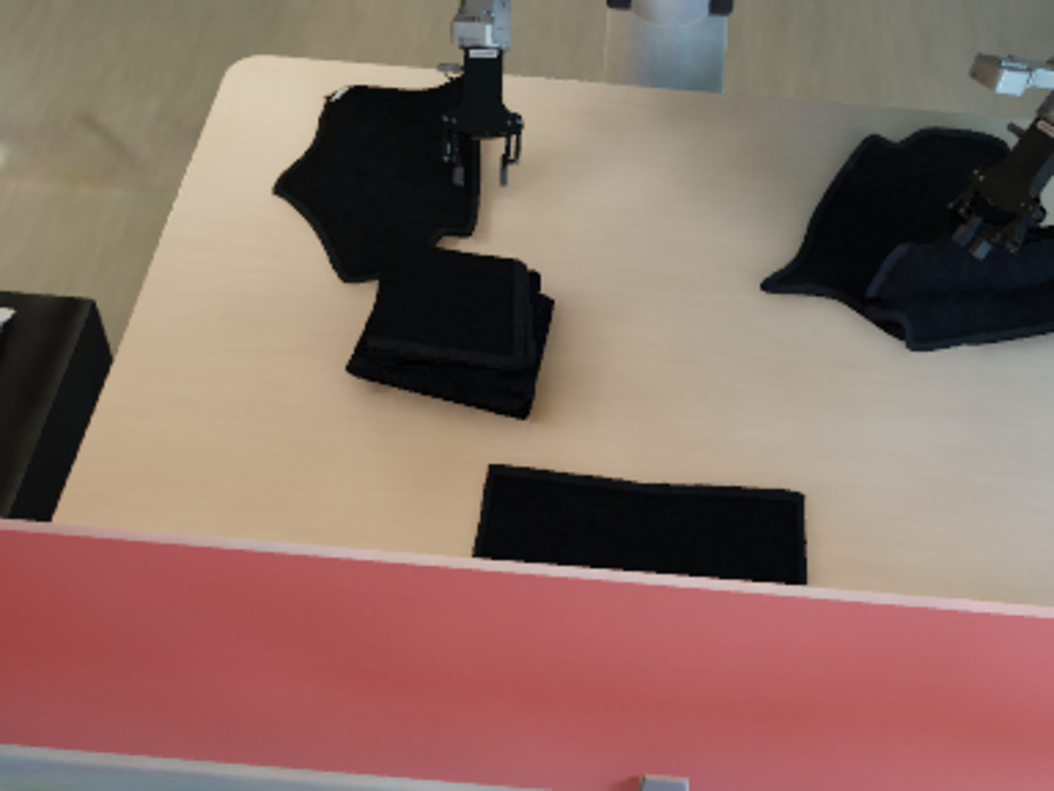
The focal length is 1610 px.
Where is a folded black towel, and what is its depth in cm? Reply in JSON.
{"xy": [443, 306], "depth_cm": 160.5}
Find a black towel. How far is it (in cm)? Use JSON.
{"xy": [915, 287], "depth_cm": 168.1}
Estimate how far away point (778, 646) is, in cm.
107.9
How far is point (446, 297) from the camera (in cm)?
161.3
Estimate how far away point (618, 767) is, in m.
1.227
